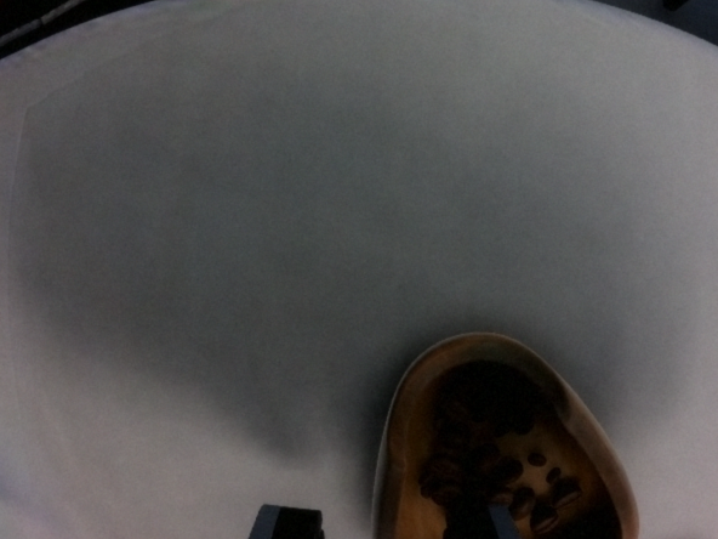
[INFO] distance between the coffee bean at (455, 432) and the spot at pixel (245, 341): 2.4 in
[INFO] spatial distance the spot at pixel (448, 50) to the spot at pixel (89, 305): 5.4 in
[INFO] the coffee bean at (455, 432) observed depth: 3.3 in
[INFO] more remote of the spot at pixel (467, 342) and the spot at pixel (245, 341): the spot at pixel (245, 341)
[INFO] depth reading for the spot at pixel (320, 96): 3.5 in
